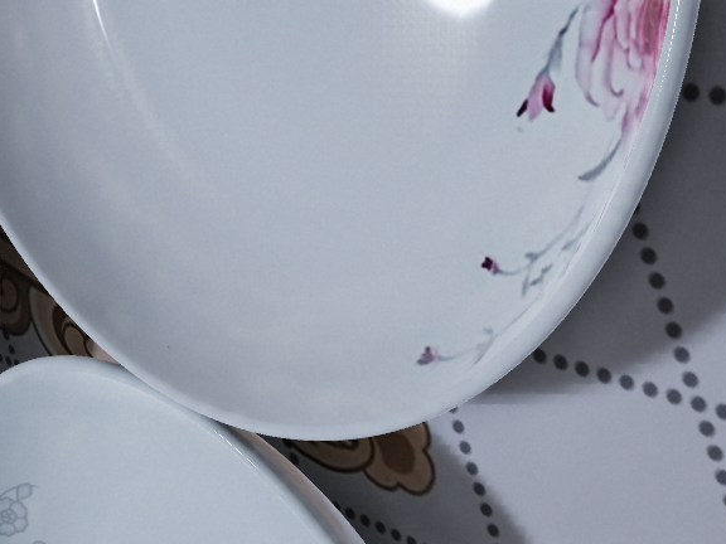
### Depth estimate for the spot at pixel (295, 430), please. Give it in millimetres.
223 millimeters

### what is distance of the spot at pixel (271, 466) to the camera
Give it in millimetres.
236 millimeters

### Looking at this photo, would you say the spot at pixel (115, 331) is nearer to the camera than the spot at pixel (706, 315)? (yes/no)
No

